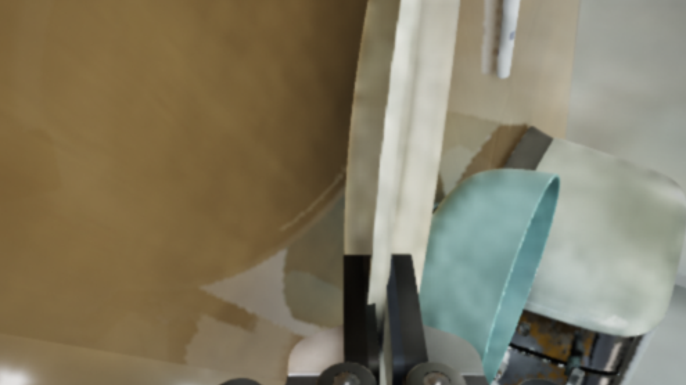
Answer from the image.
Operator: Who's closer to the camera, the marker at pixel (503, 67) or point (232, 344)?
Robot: That would be point (232, 344).
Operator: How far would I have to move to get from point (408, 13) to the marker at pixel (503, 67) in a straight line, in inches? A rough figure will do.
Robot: I'd say 14 inches.
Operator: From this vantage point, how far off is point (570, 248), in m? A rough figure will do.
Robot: That's 0.56 metres.
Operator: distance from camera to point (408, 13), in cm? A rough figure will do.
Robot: About 13 centimetres from the camera.
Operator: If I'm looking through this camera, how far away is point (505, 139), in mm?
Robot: About 607 millimetres from the camera.
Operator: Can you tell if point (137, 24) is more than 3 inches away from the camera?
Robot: yep
